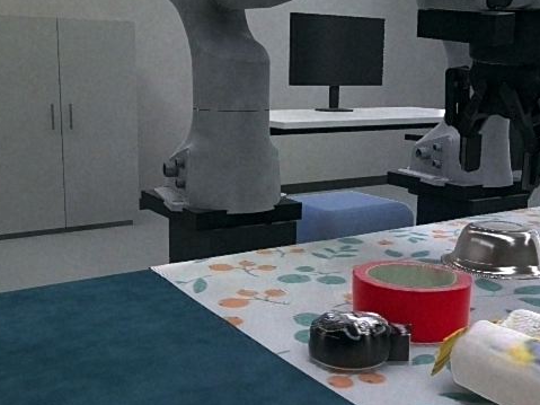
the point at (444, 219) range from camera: 51.2 in.
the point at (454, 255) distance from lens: 32.5 in.
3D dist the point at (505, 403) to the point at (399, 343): 4.1 in.
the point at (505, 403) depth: 17.8 in.
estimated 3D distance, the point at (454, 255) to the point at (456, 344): 13.9 in.
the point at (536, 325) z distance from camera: 19.7 in.
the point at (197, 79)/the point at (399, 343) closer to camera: The point at (399, 343).
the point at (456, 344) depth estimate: 19.1 in.
